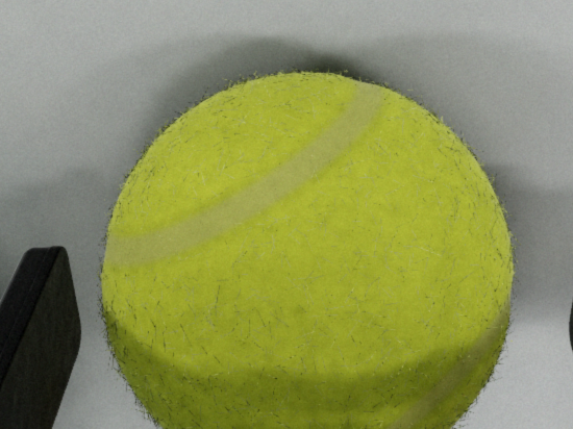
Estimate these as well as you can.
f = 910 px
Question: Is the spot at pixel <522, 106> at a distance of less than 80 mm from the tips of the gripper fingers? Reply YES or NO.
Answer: YES.

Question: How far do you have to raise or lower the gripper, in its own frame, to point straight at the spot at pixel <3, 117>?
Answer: Up: 16 mm.

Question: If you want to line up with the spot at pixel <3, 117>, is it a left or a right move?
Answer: Left.

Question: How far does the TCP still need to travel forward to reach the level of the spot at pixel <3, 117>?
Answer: About 20 mm.

